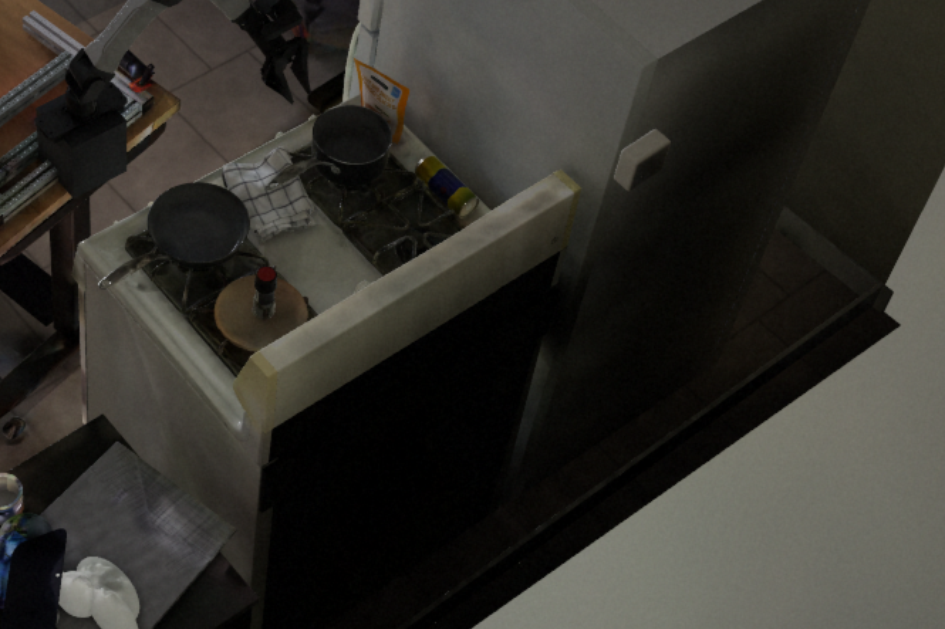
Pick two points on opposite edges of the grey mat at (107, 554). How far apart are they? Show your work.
True size ≈ 31.5 cm
Edge pixels: (49, 505), (170, 608)
Apparent size = √((170 − 49)² + (608 − 505)²) = 159 px
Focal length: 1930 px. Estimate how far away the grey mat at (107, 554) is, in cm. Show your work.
Depth = focal length × true size ÷ apparent size = 1930 × 31.5 ÷ 159 = 382.4 cm
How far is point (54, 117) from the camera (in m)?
4.110
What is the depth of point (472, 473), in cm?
431.2
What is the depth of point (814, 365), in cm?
493.7
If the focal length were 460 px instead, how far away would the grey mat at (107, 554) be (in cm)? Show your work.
Depth = focal length × true size ÷ apparent size = 460 × 31.5 ÷ 159 = 91.1 cm
